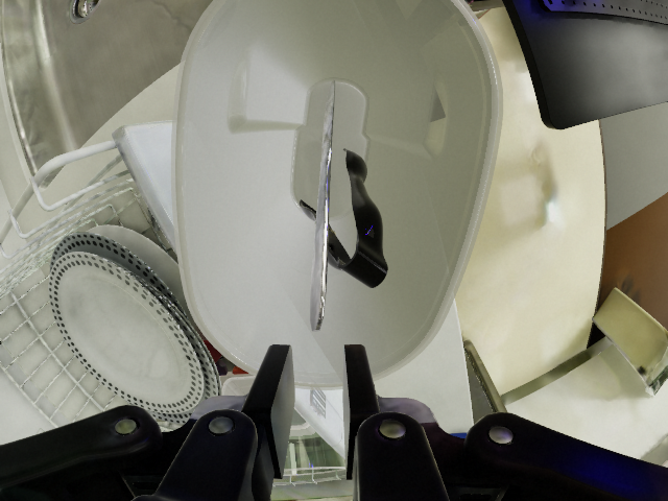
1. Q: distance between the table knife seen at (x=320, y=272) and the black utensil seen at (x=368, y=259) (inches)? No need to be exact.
Straight line: 1 inch.
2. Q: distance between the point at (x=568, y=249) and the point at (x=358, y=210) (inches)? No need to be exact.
Straight line: 66 inches.
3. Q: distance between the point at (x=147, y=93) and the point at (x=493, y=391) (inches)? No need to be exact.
Straight line: 55 inches.
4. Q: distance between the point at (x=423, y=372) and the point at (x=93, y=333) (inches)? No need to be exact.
Straight line: 20 inches.
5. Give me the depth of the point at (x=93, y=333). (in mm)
That's 303 millimeters.
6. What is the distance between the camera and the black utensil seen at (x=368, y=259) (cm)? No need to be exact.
The camera is 14 centimeters from the black utensil seen at (x=368, y=259).
